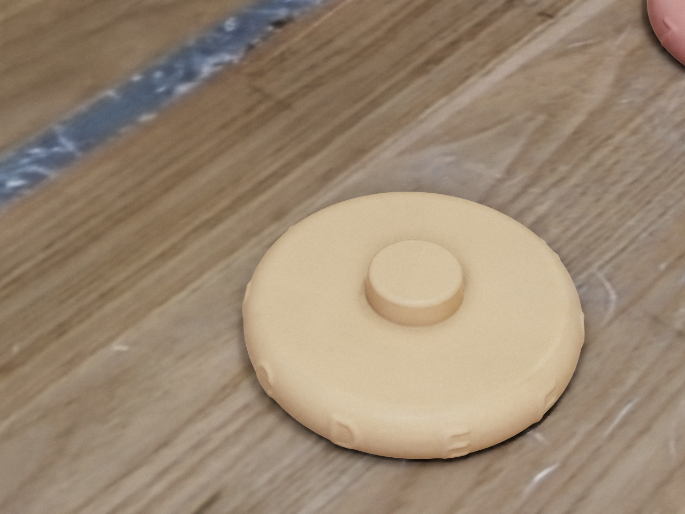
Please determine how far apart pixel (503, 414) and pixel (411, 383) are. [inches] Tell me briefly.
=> About 1.0 in.
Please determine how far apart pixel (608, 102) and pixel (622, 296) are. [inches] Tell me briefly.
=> About 3.5 in.
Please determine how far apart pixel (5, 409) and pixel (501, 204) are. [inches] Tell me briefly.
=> About 6.4 in.
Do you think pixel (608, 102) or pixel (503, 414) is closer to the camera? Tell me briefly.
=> The closer one is pixel (503, 414).
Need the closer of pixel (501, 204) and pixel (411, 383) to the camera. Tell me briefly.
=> It's pixel (411, 383).
